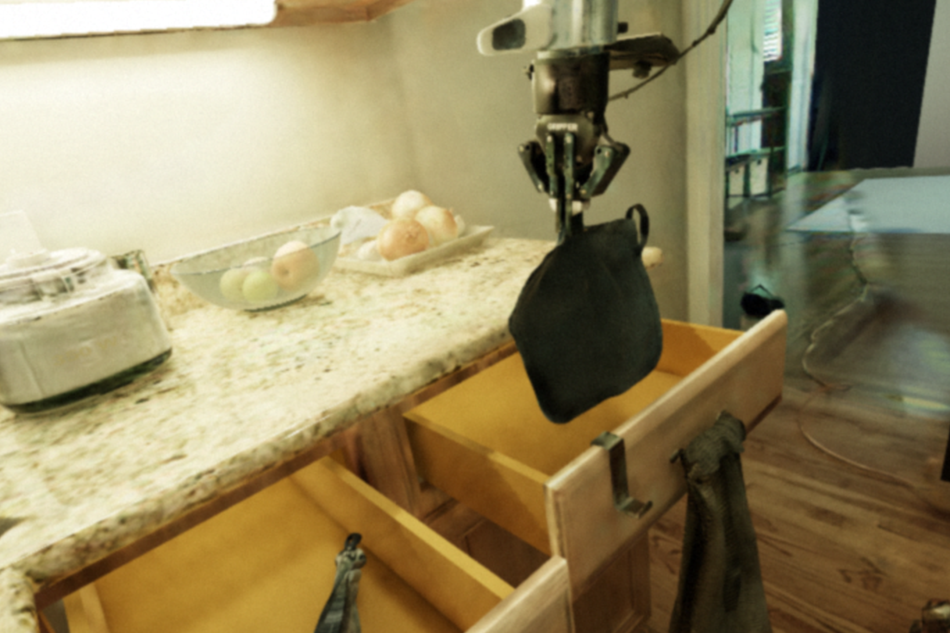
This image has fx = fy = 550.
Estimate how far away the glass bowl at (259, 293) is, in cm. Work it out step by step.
Actual size ≈ 23.9 cm
Edges: (191, 292), (337, 256)
Size in the image = √((337 − 191)² + (292 − 256)²) = 150 px
Depth = focal length × actual size ÷ size in the image = 550 × 23.9 ÷ 150 = 87.6 cm
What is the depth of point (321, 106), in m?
1.172
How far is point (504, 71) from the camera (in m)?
1.473
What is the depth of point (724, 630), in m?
0.676
